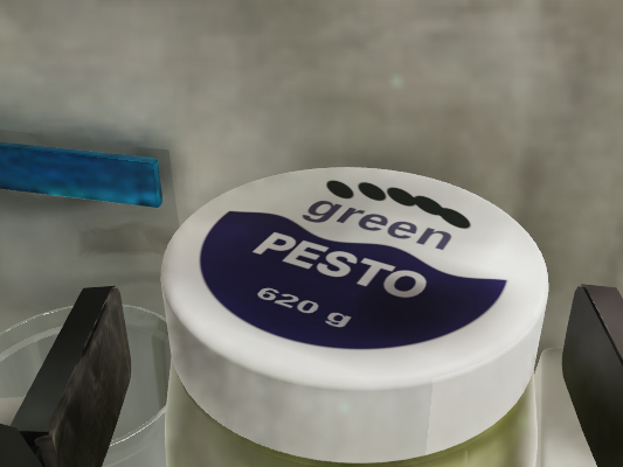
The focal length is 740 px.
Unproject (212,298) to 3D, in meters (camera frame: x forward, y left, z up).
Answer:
(0.132, 0.018, -0.011)

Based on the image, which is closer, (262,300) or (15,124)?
(262,300)

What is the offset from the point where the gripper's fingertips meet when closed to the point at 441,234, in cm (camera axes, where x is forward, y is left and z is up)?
(-0.4, -1.9, 1.1)

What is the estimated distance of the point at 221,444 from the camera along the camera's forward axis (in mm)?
133

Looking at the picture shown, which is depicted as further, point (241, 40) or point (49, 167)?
point (49, 167)

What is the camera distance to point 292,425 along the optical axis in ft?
0.396

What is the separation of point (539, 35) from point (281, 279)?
0.102 metres

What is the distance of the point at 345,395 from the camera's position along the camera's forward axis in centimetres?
11.5

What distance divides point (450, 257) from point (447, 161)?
7.6cm

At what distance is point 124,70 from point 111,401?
12.4 centimetres

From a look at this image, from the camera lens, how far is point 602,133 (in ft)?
0.646

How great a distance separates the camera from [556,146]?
20.2 centimetres

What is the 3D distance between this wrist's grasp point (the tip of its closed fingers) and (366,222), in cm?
1.4

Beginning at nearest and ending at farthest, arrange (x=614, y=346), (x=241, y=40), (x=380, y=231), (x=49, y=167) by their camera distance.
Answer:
(x=614, y=346) → (x=380, y=231) → (x=241, y=40) → (x=49, y=167)

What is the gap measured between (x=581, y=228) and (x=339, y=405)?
12.4cm

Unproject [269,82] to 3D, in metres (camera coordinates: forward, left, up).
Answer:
(0.215, 0.012, 0.044)

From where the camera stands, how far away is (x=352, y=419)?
0.118 metres

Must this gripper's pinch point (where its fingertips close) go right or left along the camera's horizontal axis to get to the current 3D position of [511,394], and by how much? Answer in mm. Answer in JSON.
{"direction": "right", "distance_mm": 28}

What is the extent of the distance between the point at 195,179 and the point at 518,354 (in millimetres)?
140

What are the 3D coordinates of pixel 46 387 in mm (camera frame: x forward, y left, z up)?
(114, 40, -23)

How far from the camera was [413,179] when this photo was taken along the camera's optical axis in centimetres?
17.1

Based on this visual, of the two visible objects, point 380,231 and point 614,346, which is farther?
point 380,231

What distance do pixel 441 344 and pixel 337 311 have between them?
0.75 inches

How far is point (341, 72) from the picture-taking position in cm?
20.8

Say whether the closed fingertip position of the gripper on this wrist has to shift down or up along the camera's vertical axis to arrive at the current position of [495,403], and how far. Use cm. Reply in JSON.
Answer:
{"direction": "down", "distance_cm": 1.8}

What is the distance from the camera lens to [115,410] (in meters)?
0.135

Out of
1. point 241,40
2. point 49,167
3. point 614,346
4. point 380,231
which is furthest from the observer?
point 49,167
